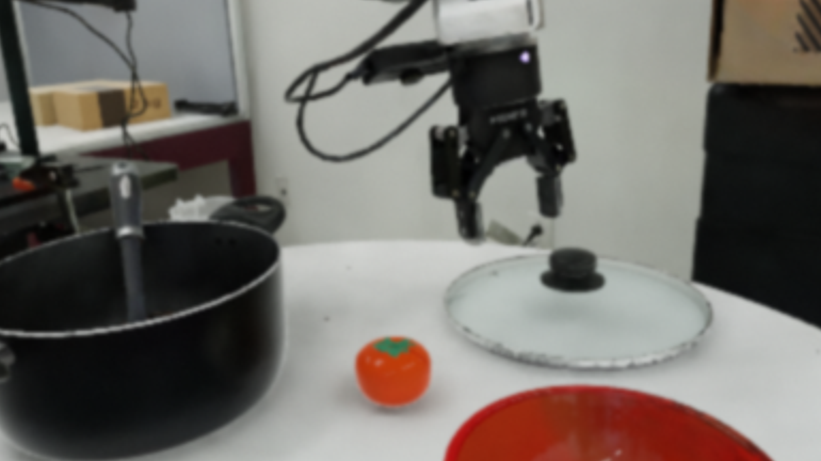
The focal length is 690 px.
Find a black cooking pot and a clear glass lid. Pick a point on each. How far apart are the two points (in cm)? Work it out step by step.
Black cooking pot: at (222, 357), depth ≈ 48.8 cm
Clear glass lid: at (587, 312), depth ≈ 60.8 cm
Difference in the image plane ≈ 29.2 cm
Depth difference = 60.8 - 48.8 = 12.0 cm
Total distance = sqrt(difference in the image plane^2 + depth difference^2) = sqrt(29.2^2 + 12.0^2) = 31.6 cm
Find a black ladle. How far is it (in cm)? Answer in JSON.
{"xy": [131, 214], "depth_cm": 65.1}
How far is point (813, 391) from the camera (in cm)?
51.9
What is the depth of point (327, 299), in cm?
73.5
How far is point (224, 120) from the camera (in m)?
2.23
